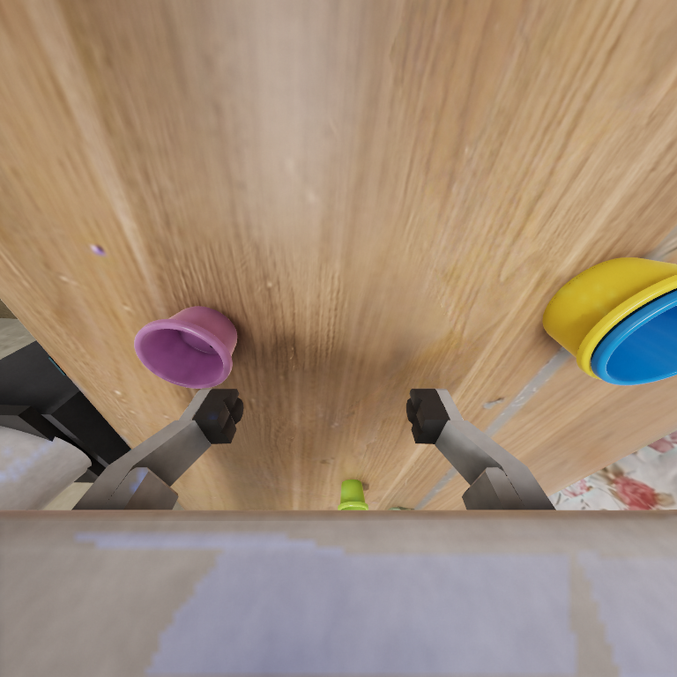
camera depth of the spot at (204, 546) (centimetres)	5
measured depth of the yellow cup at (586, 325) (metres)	0.14
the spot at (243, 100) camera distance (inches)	4
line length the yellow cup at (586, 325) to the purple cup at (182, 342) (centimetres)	29
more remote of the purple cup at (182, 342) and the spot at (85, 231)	purple cup at (182, 342)
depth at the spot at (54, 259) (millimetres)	139
